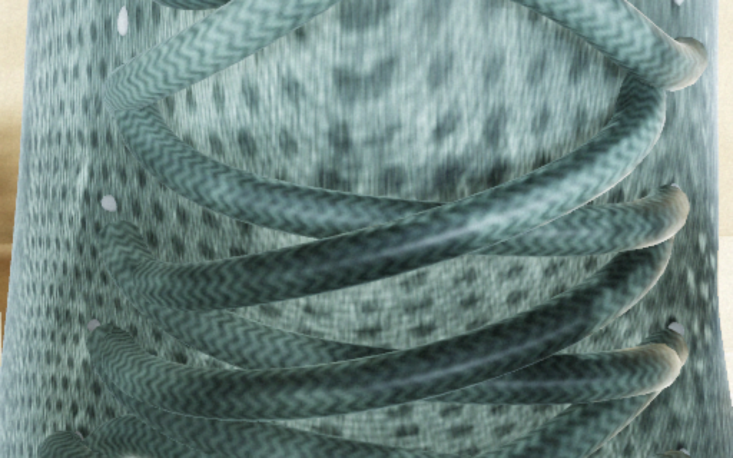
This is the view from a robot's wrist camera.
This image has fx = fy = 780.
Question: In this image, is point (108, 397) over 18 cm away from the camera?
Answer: no

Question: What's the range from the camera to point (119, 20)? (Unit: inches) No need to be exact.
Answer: approx. 3 in

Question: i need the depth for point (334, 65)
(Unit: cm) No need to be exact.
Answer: approx. 6 cm

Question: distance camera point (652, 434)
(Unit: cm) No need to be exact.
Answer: approx. 7 cm

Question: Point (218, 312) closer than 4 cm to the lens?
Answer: no

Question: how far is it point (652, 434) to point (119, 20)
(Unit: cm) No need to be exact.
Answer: approx. 6 cm

